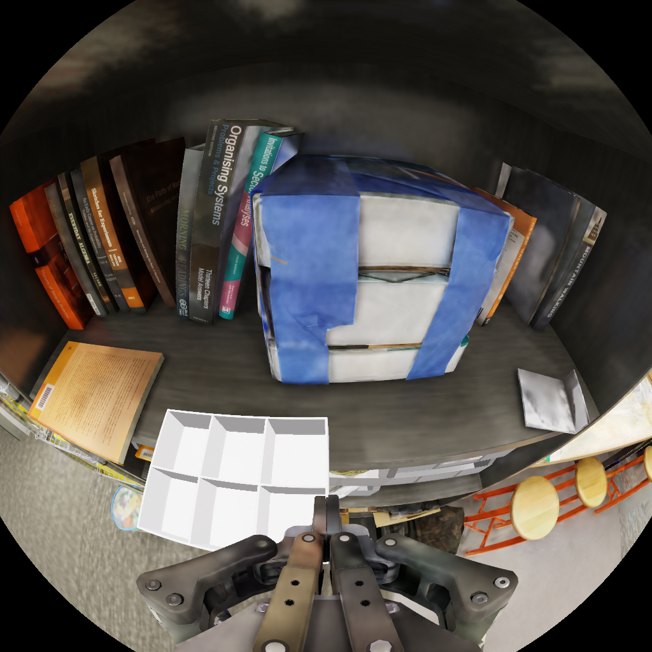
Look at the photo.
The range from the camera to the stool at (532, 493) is 76.1 centimeters.
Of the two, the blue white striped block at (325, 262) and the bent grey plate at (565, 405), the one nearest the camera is the blue white striped block.
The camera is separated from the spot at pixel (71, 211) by 19.8 centimeters.
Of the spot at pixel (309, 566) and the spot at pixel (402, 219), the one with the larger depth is the spot at pixel (402, 219).
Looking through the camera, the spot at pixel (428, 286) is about 19.4 centimeters away.
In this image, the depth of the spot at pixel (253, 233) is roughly 18.0 centimeters.
